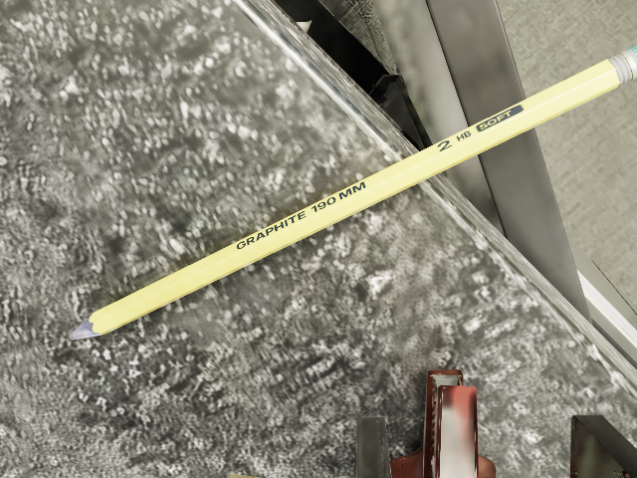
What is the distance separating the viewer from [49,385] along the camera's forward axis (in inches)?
8.08

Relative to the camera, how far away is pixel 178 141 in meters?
0.171

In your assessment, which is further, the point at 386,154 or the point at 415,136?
the point at 415,136

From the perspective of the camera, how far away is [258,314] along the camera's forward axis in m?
0.192

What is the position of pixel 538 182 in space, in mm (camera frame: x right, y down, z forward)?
(74, -19, 214)

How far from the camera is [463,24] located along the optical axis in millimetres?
194

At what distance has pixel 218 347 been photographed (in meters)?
0.197

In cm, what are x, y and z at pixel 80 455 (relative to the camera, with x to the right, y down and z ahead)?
(-8.1, 7.3, 21.7)

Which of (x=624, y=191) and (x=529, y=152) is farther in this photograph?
(x=624, y=191)

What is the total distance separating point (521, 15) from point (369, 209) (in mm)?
906

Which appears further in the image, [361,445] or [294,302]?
[294,302]

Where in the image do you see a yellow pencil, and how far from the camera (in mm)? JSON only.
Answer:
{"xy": [446, 148], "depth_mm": 164}

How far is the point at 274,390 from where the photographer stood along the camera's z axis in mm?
204

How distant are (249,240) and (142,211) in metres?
0.031

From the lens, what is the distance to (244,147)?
172 mm

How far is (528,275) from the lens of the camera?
0.630ft

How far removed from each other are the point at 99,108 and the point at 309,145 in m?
0.056

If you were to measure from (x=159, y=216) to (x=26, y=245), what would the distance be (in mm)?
41
